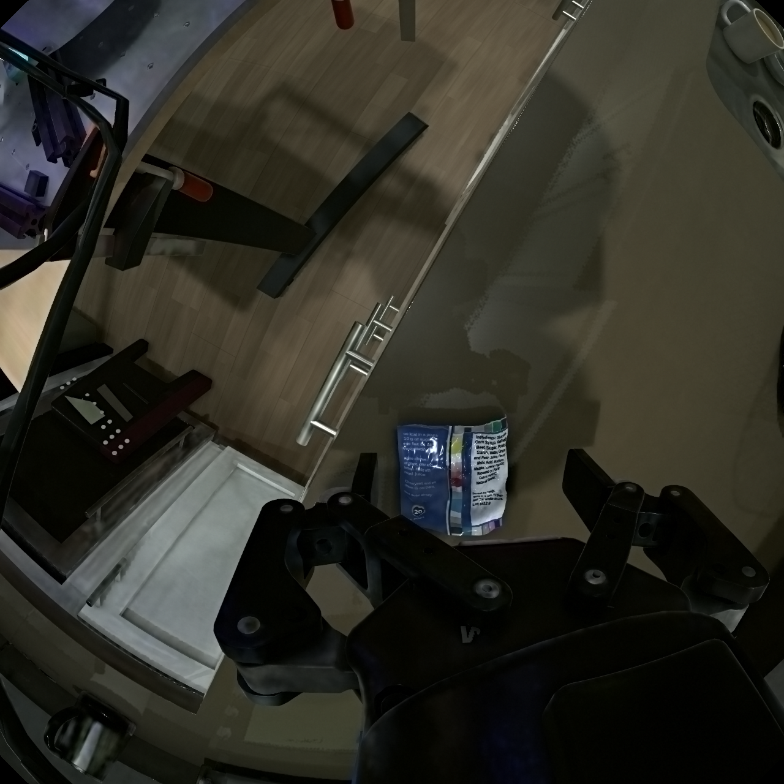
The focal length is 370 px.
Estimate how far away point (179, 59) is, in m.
0.141
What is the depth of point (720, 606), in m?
0.057
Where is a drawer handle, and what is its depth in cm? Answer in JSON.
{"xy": [321, 397], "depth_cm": 32.5}
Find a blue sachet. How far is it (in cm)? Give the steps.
Position in the image: (435, 484)
Edge pixels: (400, 479), (507, 474)
Span in the image = √((507 − 400)² + (479 − 474)²) = 107 px
Physical span ≈ 6.3 cm
Depth = focal length × physical span ÷ span in the image = 370 × 6.3 ÷ 107 = 21.8 cm
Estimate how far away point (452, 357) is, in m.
0.193
